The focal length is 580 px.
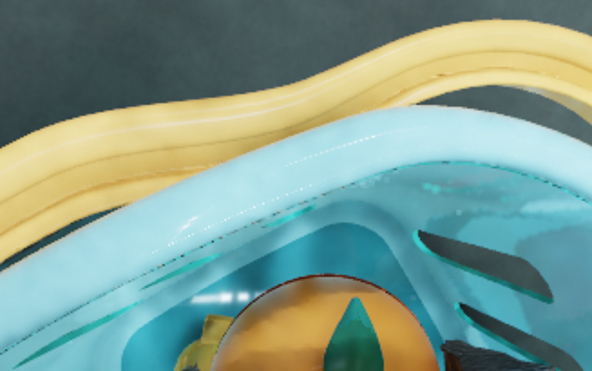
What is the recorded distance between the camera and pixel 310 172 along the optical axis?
3.20 inches

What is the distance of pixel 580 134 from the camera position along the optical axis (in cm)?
21.6

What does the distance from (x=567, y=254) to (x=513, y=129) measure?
43mm

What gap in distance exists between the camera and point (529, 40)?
8.8cm

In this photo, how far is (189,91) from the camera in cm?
20.7

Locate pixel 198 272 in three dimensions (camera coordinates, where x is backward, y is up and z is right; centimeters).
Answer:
(-20.9, -3.1, -3.5)

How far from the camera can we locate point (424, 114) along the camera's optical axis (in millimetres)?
83

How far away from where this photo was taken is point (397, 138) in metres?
0.081

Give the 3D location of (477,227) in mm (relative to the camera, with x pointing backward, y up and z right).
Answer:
(-145, -11, 46)

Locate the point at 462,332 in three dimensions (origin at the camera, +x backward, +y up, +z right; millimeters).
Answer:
(-216, -56, 64)

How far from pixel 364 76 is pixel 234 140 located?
0.070 feet

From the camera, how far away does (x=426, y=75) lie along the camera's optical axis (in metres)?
0.091

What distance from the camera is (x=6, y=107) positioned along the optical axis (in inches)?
8.06

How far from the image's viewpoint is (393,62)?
8.7 cm
